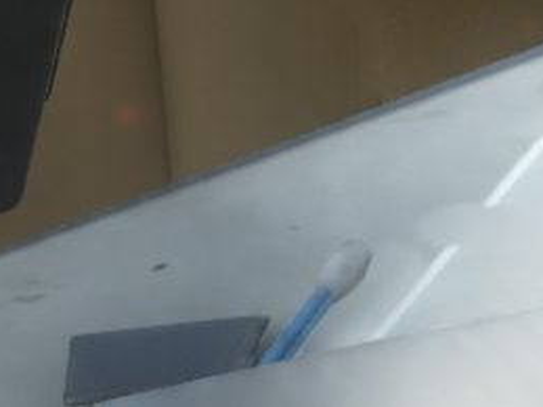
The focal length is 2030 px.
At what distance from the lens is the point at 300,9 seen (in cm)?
107.3

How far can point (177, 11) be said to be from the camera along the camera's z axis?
1.19 meters

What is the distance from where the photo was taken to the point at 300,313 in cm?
25.8

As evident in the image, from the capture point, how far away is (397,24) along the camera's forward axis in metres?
1.00

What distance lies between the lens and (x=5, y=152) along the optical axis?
22.4cm

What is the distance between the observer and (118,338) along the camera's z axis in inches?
10.28

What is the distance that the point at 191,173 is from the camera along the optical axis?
122.6 centimetres

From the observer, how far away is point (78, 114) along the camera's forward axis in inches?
47.30
